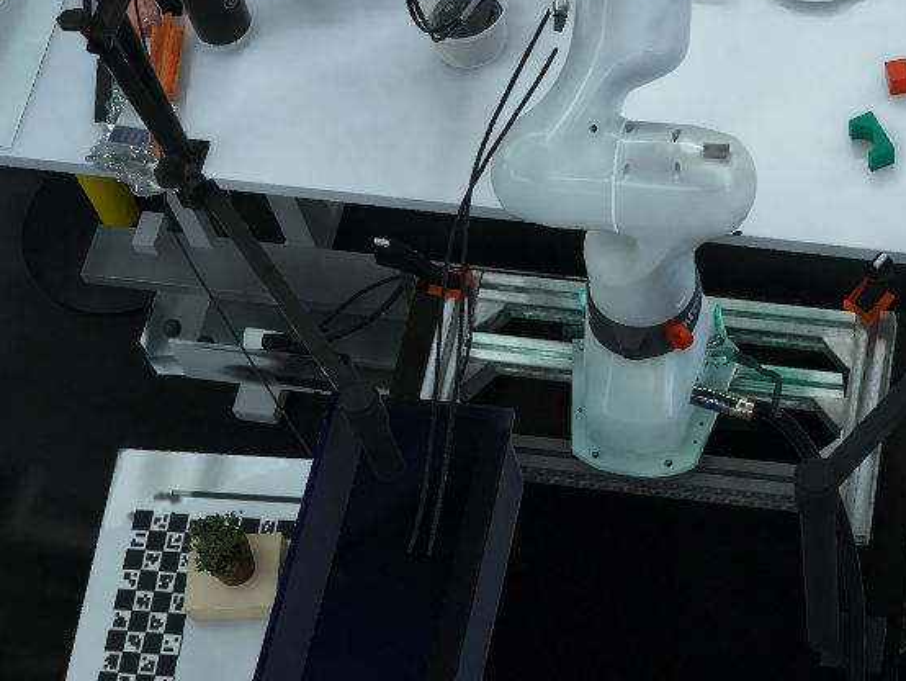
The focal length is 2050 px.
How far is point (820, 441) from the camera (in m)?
2.231
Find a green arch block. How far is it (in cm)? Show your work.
Pixel: (883, 146)
Edge pixels: (856, 116), (886, 165)
Size in the image = sqrt((886 - 856)^2 + (165 - 116)^2) = 57 px
Actual size ≈ 6.7 cm
Distance from the camera = focal length * actual size / size in the image = 2050 * 6.7 / 57 = 241.0 cm
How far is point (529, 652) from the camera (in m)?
2.143
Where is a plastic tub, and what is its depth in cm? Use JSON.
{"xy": [476, 56], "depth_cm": 249.1}
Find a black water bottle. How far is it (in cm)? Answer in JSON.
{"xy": [228, 15], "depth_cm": 251.3}
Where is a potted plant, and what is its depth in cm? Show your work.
Pixel: (234, 563)
Edge pixels: (199, 555), (249, 544)
Size in the image = sqrt((249 - 199)^2 + (555 - 544)^2) = 51 px
Actual size ≈ 5.4 cm
Distance from the camera = focal length * actual size / size in the image = 2050 * 5.4 / 51 = 217.1 cm
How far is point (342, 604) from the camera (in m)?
2.028
